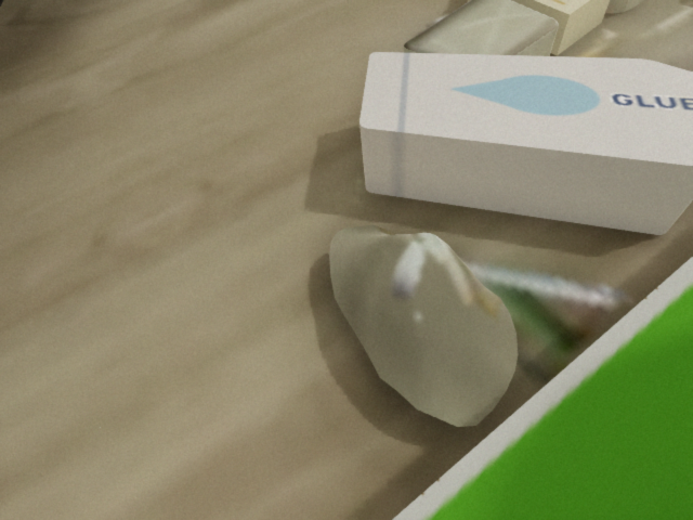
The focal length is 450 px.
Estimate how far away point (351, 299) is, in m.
0.125
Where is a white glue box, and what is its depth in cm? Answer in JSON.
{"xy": [566, 150], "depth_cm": 12.5}
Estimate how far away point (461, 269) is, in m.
0.119
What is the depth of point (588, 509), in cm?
7.3
